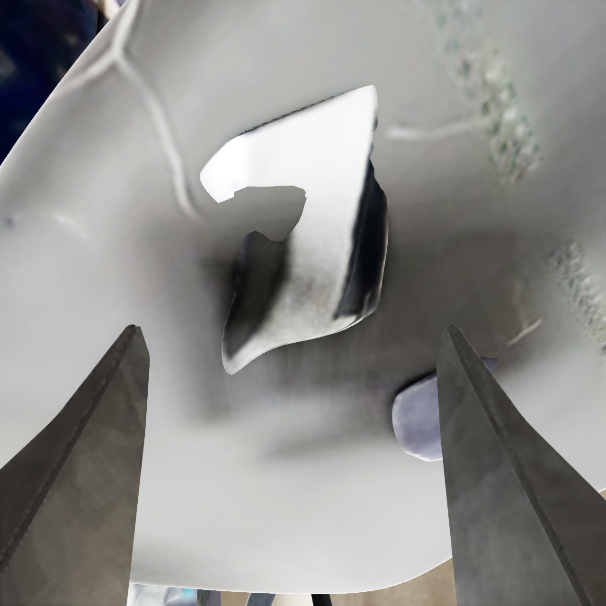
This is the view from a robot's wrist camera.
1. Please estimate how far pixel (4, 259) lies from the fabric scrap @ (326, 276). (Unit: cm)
Close to 9.0 centimeters.
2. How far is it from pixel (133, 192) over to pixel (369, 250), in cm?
Around 7.1 centimeters.
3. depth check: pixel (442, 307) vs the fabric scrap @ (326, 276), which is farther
Pixel (442, 307) sits farther back.
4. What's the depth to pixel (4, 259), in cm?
The camera is 11.2 centimeters from pixel (4, 259).
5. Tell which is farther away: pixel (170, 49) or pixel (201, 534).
Pixel (201, 534) is further away.
